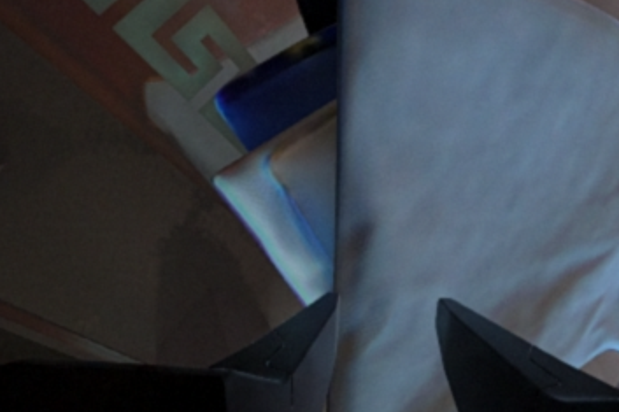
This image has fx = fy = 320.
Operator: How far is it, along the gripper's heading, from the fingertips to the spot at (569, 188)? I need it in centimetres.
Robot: 9.0
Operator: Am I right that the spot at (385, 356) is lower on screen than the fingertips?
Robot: yes
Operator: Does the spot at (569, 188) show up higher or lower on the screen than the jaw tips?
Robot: higher
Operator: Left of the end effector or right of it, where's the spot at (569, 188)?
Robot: right
